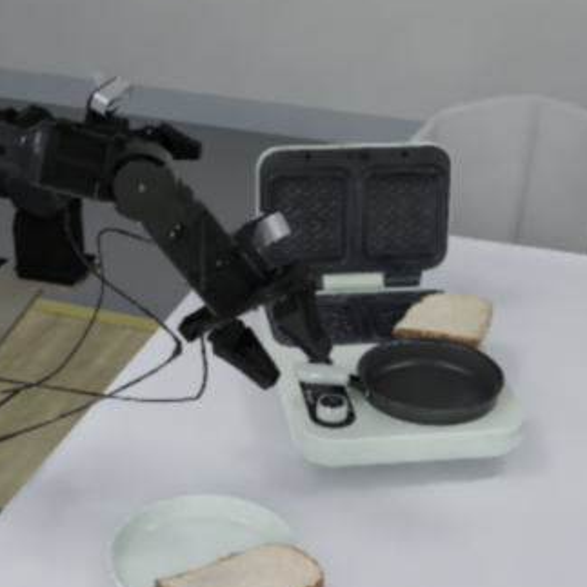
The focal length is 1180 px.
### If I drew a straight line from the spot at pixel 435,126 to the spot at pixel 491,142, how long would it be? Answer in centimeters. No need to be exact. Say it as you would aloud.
ten centimetres

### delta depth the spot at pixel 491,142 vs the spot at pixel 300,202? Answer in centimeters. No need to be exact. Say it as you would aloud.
forty-eight centimetres

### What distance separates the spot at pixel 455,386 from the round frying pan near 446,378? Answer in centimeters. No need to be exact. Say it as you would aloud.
two centimetres

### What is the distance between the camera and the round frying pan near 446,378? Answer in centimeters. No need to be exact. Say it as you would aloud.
one hundred thirty-six centimetres

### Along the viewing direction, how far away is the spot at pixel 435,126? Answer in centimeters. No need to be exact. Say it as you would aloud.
one hundred ninety-seven centimetres

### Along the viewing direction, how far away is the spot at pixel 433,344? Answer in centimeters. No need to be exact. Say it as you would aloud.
one hundred thirty-eight centimetres

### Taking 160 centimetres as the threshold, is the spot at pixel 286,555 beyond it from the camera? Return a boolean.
false

